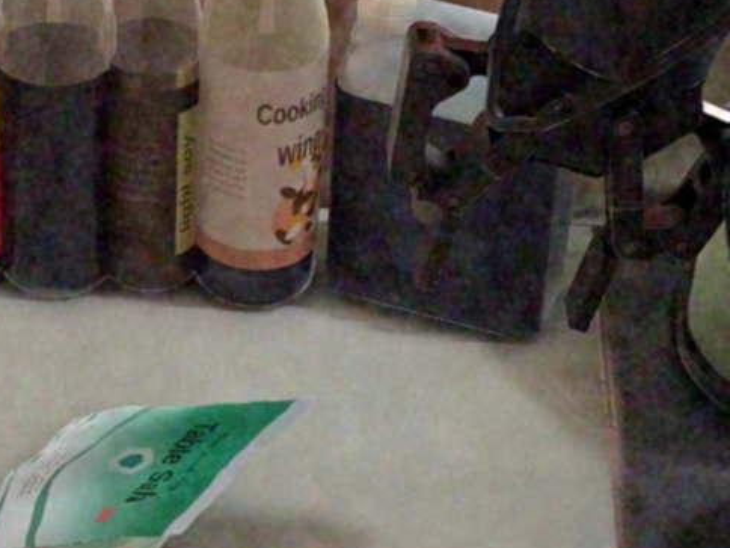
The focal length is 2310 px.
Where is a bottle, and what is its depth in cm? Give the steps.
Location: (261, 112)
Opposite edges: (197, 116), (324, 119)
Size in pixels = sqrt((324 - 197)**2 + (119 - 116)**2) = 127 px
True size ~ 6.4 cm
Depth = focal length * true size / size in pixels = 2310 * 6.4 / 127 = 116.4 cm
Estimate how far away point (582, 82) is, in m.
0.853
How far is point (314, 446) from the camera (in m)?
1.129
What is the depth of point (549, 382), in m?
1.171
